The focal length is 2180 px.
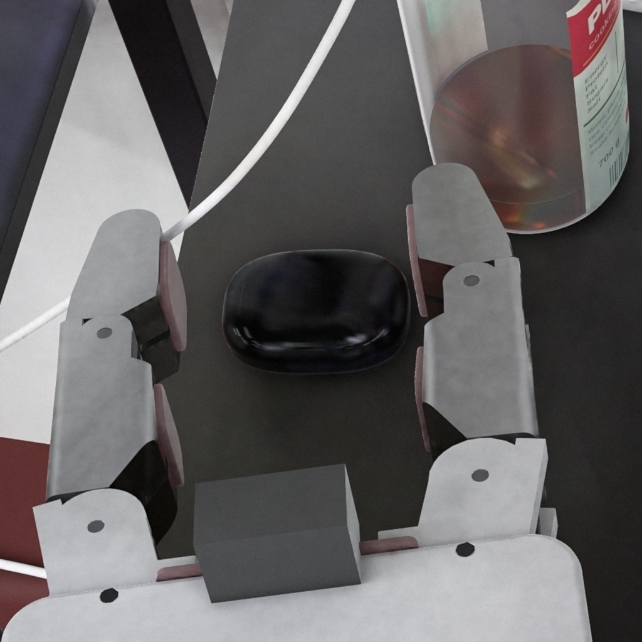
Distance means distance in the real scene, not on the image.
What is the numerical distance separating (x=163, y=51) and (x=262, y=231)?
0.27 metres

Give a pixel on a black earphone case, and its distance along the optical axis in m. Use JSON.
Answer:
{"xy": [358, 293], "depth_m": 0.728}

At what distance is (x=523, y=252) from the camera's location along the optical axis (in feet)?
2.48

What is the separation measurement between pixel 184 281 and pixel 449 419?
7.29 inches

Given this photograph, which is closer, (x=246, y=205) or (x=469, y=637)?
(x=469, y=637)

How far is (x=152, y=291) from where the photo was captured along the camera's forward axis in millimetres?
679

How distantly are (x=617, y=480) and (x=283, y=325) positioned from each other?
12.1 centimetres

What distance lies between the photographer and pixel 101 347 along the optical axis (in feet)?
2.17

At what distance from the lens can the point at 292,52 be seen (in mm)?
817

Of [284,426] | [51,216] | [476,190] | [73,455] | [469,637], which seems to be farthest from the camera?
[51,216]

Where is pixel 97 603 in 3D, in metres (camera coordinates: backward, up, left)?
(-0.581, -0.075, 0.060)

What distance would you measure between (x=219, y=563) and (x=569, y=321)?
0.22m

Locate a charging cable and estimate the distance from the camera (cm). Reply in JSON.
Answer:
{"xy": [338, 24], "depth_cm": 66.5}

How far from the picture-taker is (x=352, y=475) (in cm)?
72.2

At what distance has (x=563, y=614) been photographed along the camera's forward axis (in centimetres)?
55.1

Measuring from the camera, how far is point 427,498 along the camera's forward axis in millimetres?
592

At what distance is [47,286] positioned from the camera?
143.3cm

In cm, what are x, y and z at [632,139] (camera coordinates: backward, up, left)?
(-77.2, 6.4, -11.0)

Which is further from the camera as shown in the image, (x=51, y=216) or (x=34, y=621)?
(x=51, y=216)
